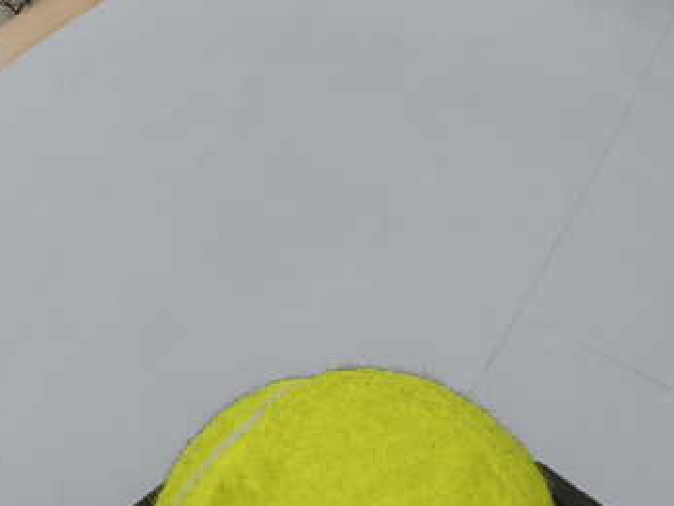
The camera depth at the point at (624, 449) is 16.2 centimeters.
The camera depth at the point at (167, 87) is 28.4 centimeters.
The camera depth at the point at (10, 369) is 18.8 centimeters.
The camera depth at the point at (145, 250) is 21.8 centimeters.
The camera depth at the point at (188, 22) is 32.6 centimeters.
The camera depth at the point at (22, 74) is 30.8 centimeters.
As far as I can tell, the point at (371, 259) is 21.0 centimeters from the camera.
The direct distance between the point at (167, 87) and the point at (371, 259) works out to 14.2 centimeters.
